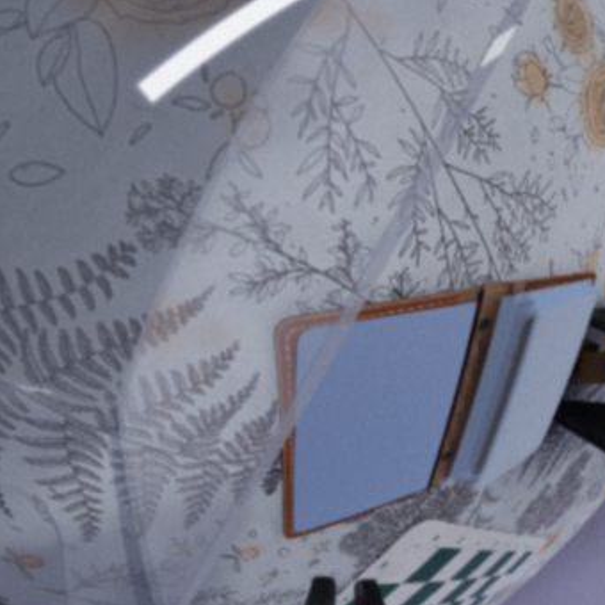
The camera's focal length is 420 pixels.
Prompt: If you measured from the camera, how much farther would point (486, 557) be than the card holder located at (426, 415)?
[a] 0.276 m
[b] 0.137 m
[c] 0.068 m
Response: b

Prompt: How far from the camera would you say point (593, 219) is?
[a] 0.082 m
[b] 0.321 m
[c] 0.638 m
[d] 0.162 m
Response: d

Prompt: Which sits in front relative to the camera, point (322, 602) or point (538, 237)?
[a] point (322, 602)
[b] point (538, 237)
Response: a

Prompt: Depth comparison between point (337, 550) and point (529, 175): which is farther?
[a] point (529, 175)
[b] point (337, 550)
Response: b

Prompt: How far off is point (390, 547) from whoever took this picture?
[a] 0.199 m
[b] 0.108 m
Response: a

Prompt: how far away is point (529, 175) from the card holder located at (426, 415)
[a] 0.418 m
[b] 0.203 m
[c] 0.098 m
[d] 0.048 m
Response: c

